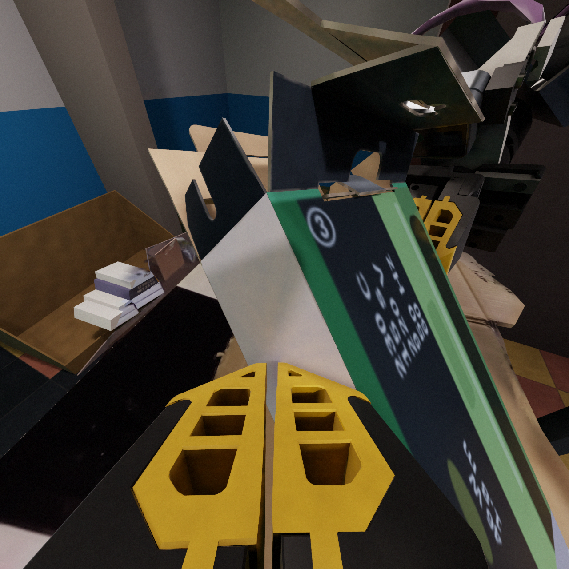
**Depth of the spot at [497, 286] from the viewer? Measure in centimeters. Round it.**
49

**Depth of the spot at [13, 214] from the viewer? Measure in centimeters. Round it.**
127

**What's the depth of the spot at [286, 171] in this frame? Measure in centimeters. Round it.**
7

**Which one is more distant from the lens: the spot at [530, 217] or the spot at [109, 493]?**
spot at [530, 217]

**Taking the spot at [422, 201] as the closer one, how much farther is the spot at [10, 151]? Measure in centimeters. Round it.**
102

